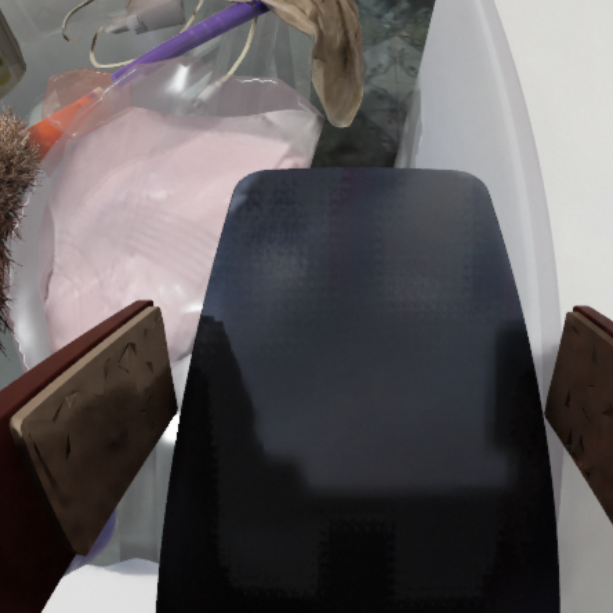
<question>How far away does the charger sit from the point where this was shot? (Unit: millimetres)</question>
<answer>250</answer>
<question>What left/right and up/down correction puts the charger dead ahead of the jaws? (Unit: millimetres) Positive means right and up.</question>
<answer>-167, 181</answer>
